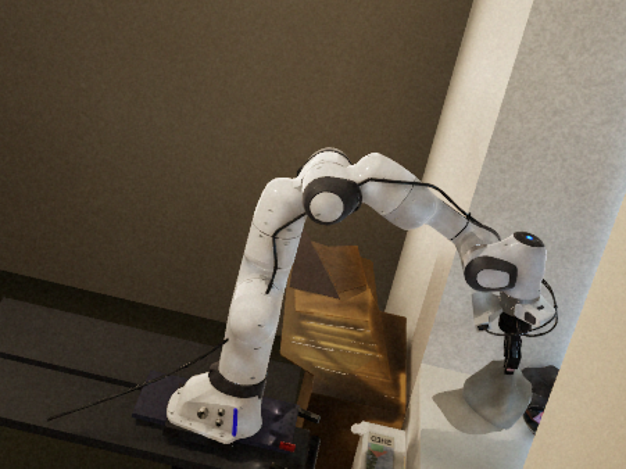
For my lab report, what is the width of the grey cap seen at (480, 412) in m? Approximately 0.14 m.
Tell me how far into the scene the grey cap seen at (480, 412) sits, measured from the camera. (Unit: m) Approximately 2.50 m.
